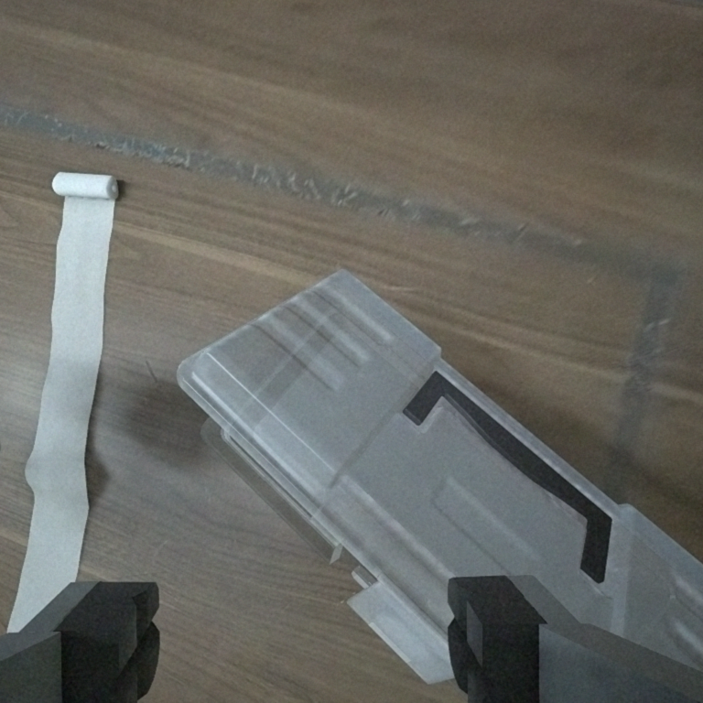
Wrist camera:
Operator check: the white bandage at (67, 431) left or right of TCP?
left

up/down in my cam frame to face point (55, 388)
up

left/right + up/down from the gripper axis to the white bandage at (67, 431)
left by 208 mm, down by 23 mm

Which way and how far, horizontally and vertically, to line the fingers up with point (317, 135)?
right by 6 mm, up by 242 mm

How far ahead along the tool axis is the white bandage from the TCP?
308 mm

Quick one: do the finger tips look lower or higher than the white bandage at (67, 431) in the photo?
lower

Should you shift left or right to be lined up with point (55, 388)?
left

